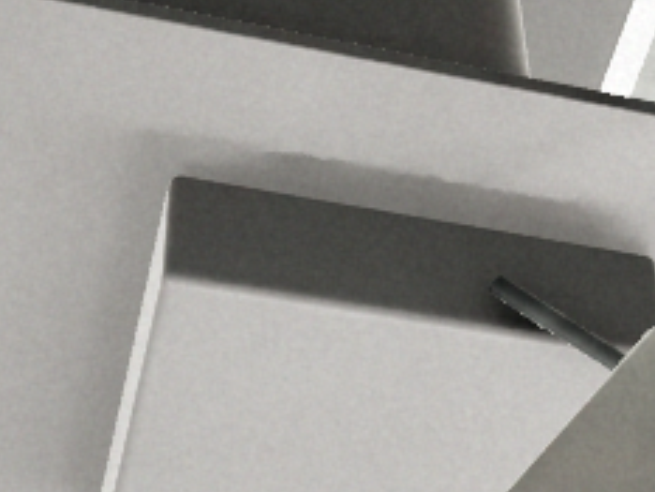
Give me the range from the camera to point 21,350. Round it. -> 52 cm, roughly.
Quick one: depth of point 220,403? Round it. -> Somewhere near 48 cm.
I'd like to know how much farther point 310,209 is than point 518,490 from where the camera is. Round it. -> My estimate is 40 cm.
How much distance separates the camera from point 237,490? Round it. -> 50 cm or so.
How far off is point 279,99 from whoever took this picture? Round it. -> That's 47 cm.
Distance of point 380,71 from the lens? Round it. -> Around 47 cm.
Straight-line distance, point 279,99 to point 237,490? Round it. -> About 10 cm apart.
